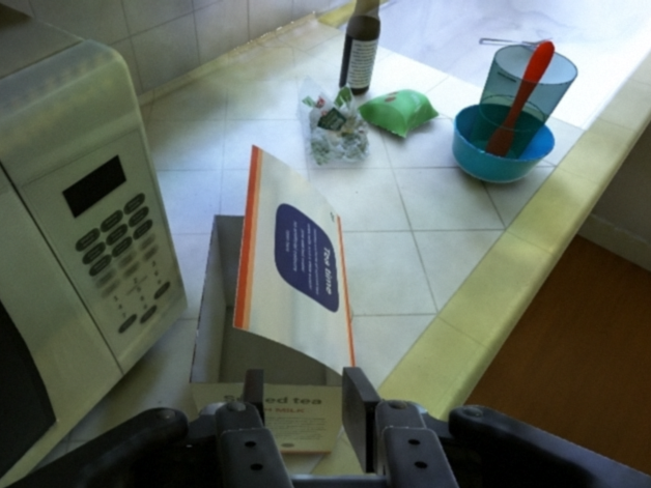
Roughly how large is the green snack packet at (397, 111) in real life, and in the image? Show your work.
Real span ≈ 8.2 cm
Endpoints: (377, 125), (424, 94)
Span in the image = √((424 − 377)² + (125 − 94)²) = 56 px
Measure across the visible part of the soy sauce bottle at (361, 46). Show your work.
Real span ≈ 4.7 cm
Endpoints: (344, 44), (377, 49)
Span in the image = √((377 − 344)² + (49 − 44)²) = 33 px
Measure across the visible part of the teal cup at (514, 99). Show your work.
Real span ≈ 7.8 cm
Endpoints: (483, 89), (552, 112)
Span in the image = √((552 − 483)² + (112 − 89)²) = 73 px
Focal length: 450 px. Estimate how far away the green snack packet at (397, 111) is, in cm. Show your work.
Depth = focal length × real span ÷ span in the image = 450 × 8.2 ÷ 56 = 65.9 cm
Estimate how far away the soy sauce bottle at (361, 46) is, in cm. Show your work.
Depth = focal length × real span ÷ span in the image = 450 × 4.7 ÷ 33 = 64.1 cm
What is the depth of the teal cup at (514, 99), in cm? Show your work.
Depth = focal length × real span ÷ span in the image = 450 × 7.8 ÷ 73 = 48.1 cm
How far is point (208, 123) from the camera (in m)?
0.625
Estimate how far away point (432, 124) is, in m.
0.633
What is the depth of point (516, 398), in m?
1.274
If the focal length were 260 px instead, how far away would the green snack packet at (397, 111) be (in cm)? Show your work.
Depth = focal length × real span ÷ span in the image = 260 × 8.2 ÷ 56 = 38.1 cm
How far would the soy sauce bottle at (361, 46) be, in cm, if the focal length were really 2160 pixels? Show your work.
Depth = focal length × real span ÷ span in the image = 2160 × 4.7 ÷ 33 = 307.6 cm
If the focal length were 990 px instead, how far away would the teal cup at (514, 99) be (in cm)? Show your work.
Depth = focal length × real span ÷ span in the image = 990 × 7.8 ÷ 73 = 105.8 cm
